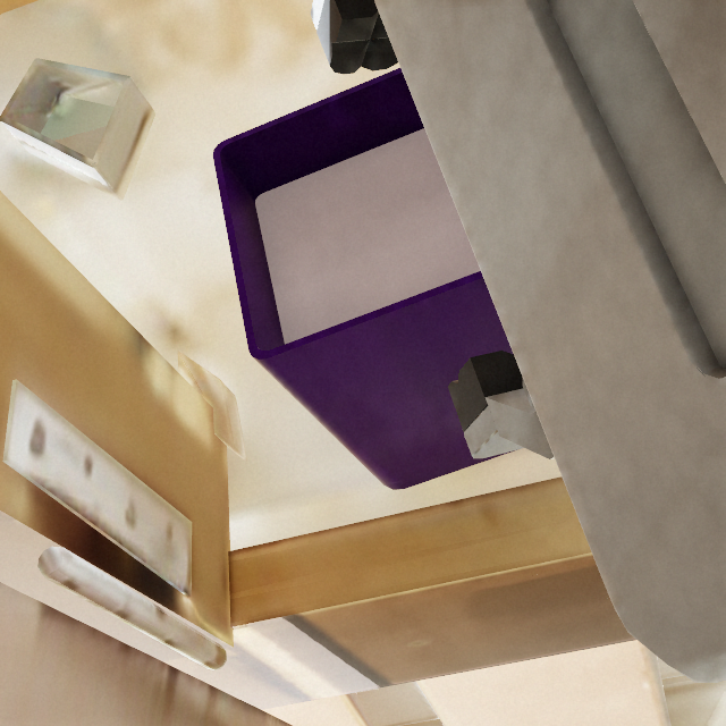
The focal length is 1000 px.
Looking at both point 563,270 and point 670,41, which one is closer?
point 670,41

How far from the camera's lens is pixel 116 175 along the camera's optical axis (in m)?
0.419

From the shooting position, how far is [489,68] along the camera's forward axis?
0.437 feet

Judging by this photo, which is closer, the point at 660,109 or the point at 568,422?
the point at 660,109

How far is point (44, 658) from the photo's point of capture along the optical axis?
192 mm

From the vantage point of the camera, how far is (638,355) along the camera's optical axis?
0.114 m

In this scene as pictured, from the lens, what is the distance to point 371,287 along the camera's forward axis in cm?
26.1

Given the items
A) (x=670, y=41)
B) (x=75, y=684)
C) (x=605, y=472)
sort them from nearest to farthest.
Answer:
(x=670, y=41) → (x=605, y=472) → (x=75, y=684)

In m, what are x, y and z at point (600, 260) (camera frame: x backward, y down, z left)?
(-0.118, -0.012, -0.028)

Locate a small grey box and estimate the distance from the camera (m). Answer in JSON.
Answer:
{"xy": [115, 129], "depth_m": 0.417}

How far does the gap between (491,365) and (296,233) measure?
113 mm

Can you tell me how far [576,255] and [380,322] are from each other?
112mm

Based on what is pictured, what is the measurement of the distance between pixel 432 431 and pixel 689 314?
18.0 centimetres

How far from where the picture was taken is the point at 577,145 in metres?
0.118

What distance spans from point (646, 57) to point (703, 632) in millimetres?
64

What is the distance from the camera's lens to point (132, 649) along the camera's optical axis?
224mm

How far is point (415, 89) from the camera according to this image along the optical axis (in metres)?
0.156

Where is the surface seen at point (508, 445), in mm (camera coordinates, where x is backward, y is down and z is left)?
(-187, 15, -27)
